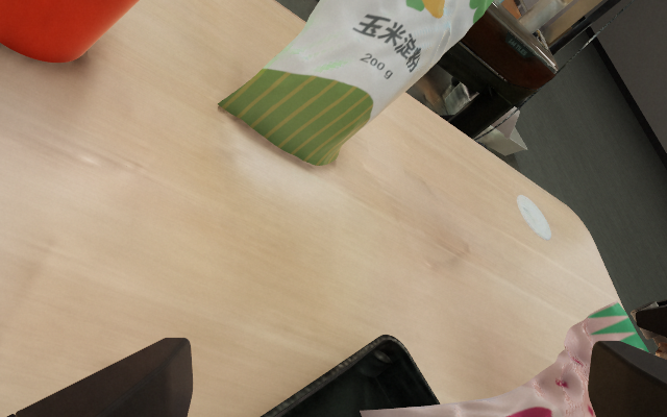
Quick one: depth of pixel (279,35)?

approx. 0.710 m

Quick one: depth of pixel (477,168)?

approx. 0.904 m

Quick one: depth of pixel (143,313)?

approx. 0.388 m

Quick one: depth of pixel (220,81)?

approx. 0.581 m

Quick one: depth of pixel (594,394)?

approx. 0.107 m

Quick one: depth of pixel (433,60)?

approx. 0.573 m

